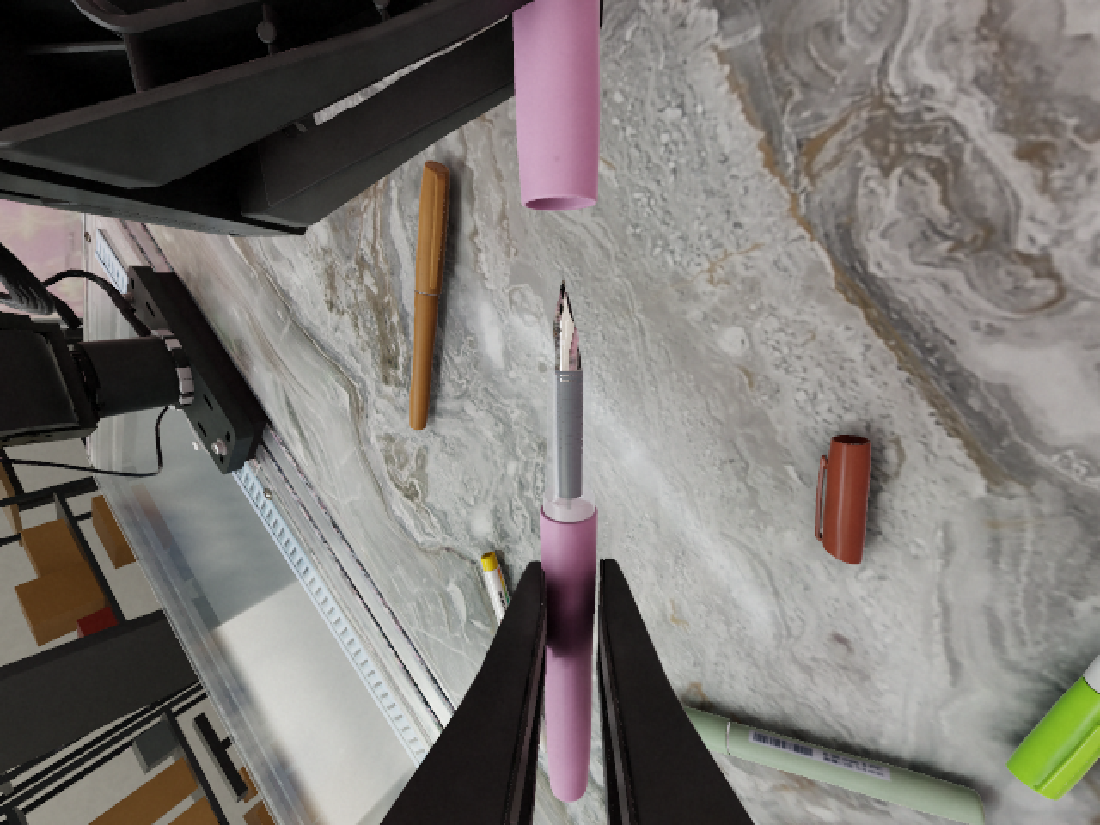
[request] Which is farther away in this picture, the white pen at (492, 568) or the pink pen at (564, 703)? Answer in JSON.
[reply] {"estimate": "white pen"}
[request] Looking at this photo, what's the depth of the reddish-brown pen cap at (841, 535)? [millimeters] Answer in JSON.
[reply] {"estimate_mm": 144}
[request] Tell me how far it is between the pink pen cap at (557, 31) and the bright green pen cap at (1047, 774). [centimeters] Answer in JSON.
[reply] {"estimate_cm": 22.6}
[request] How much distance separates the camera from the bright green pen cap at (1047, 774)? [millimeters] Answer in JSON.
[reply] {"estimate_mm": 129}
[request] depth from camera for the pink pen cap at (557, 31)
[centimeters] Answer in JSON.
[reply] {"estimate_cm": 6.4}
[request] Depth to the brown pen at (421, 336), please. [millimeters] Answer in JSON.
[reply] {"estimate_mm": 231}
